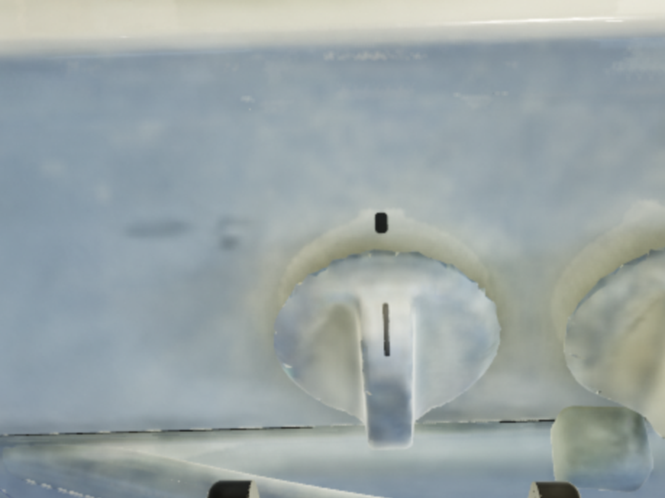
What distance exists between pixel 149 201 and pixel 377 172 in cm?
5.2

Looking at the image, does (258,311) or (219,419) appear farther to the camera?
(219,419)

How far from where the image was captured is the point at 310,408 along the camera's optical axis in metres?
0.195

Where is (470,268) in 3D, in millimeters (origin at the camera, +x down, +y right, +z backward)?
(5, 34, -158)

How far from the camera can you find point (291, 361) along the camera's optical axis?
0.164 meters

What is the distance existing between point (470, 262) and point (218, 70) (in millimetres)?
74

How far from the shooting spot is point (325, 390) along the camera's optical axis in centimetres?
17.1

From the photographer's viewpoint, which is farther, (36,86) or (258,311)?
(258,311)

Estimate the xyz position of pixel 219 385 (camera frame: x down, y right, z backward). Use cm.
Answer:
(3.9, -3.2, -18.9)

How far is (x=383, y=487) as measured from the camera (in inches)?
10.50

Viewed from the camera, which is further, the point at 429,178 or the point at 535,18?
the point at 429,178

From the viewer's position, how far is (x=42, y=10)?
134 millimetres

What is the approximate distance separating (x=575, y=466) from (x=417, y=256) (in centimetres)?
8.5

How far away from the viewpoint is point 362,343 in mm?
142

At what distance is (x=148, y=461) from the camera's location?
232 mm

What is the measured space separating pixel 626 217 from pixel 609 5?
0.049m

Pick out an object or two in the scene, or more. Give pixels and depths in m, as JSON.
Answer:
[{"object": "stove knob", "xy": [390, 352], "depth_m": 0.141}]

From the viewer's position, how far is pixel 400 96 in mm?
128
